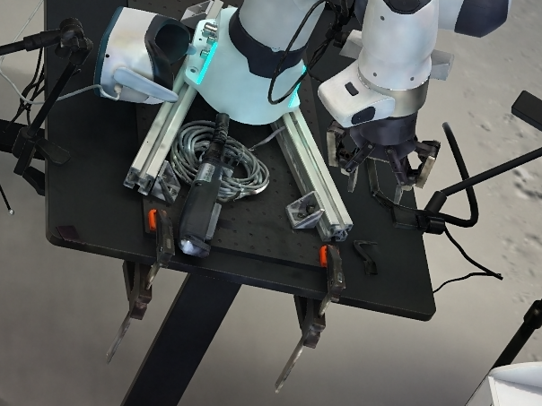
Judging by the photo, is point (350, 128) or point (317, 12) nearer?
point (350, 128)

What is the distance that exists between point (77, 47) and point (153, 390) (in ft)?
2.172

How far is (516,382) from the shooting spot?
113.62 inches

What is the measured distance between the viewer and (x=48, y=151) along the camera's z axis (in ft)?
9.678

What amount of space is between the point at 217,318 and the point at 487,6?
86.3 centimetres

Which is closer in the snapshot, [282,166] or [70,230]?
[70,230]

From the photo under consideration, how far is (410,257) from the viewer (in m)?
3.098

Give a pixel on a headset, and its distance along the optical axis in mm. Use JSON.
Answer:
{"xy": [132, 58], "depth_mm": 2936}

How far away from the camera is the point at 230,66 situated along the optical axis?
305.0cm

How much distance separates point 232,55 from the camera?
119.74 inches

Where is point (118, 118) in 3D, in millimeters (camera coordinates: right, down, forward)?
(-228, -126, 3067)

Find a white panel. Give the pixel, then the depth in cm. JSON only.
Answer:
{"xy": [519, 374], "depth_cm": 287.4}

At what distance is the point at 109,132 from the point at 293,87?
1.769 ft

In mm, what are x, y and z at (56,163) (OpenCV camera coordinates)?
(-308, -57, 2941)

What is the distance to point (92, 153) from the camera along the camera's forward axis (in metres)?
2.992

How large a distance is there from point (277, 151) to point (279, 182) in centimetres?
6.8

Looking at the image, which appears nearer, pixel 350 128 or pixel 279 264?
pixel 350 128

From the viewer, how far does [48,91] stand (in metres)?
3.050

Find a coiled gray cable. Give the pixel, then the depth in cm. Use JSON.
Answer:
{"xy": [237, 193], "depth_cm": 300.7}

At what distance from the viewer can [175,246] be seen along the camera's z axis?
292.0 centimetres
